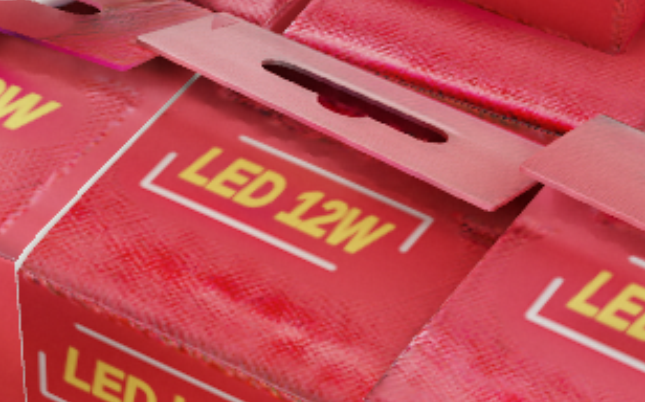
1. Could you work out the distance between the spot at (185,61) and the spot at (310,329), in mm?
45 millimeters
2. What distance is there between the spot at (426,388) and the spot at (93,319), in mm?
46 millimeters
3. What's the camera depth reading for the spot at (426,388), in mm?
416 millimeters
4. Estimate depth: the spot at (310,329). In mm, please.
424 millimeters
